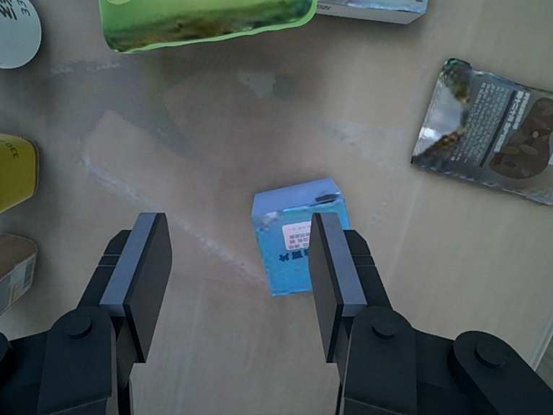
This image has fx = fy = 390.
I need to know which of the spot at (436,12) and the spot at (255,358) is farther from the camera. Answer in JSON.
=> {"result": "spot at (255,358)"}
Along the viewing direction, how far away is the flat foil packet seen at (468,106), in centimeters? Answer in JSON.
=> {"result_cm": 33.0}
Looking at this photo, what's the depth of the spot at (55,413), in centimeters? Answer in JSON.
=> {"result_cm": 5.9}
